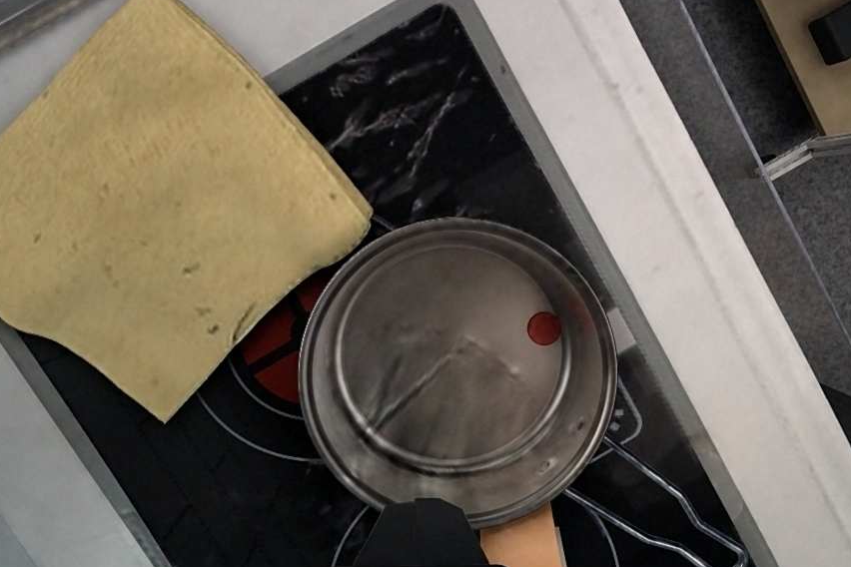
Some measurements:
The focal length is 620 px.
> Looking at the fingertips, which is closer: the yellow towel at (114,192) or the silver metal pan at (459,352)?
The silver metal pan.
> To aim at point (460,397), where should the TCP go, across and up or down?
1.1 cm right and 1.4 cm up.
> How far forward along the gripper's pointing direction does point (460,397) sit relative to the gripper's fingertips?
Approximately 6.5 cm.
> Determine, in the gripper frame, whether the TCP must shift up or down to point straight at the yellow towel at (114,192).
Up.
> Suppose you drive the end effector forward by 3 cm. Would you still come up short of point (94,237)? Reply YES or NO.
YES.
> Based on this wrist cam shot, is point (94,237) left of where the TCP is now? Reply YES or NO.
YES.
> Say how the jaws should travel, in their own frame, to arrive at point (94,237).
10.8 cm left, 7.2 cm up and 5.6 cm forward.
